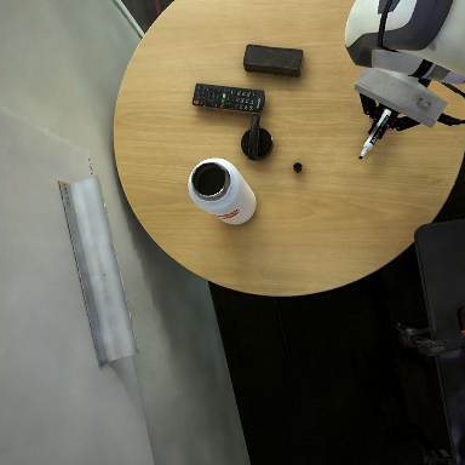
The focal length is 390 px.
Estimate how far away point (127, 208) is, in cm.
93.8
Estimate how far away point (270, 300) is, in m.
1.469
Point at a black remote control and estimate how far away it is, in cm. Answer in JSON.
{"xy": [205, 97], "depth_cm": 85.3}
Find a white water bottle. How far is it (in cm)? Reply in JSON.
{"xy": [227, 205], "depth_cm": 64.2}
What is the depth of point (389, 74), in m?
0.589
